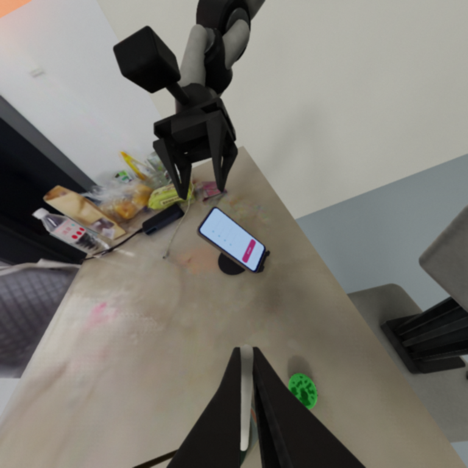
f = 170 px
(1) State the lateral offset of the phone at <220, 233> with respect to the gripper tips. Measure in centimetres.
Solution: left: 3.6 cm
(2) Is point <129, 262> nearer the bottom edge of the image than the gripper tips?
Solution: no
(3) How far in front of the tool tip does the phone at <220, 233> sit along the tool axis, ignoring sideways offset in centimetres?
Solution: 27.3 cm
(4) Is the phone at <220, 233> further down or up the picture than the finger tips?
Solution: up
